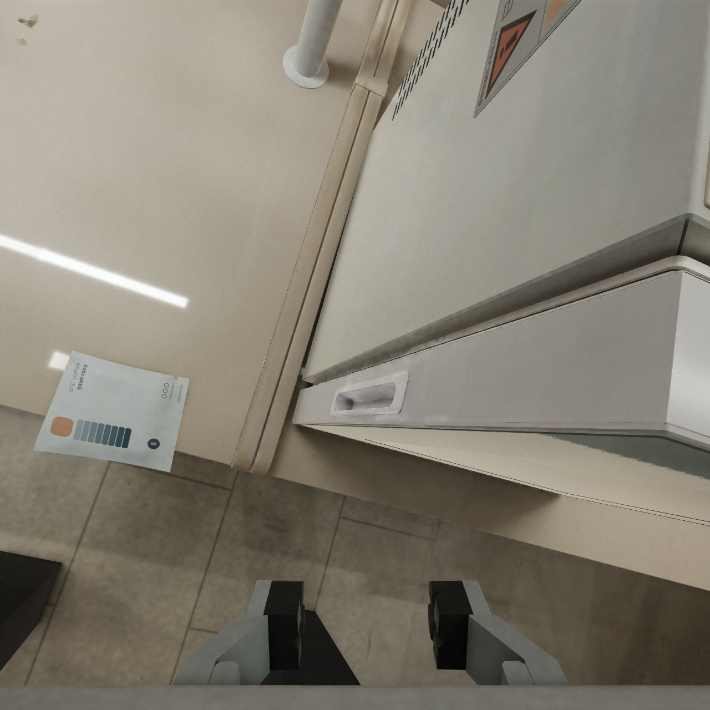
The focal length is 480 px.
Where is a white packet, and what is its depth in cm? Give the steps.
Location: (115, 419)
Endpoints: (101, 459), (121, 364)
Size in the image = √((121 − 101)² + (459 − 364)²) = 97 px
Real size ≈ 9.4 cm
Depth = focal length × real size ÷ size in the image = 480 × 9.4 ÷ 97 = 46.5 cm
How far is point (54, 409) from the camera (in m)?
0.464
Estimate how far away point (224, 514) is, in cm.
132.4
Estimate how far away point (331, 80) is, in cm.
60.7
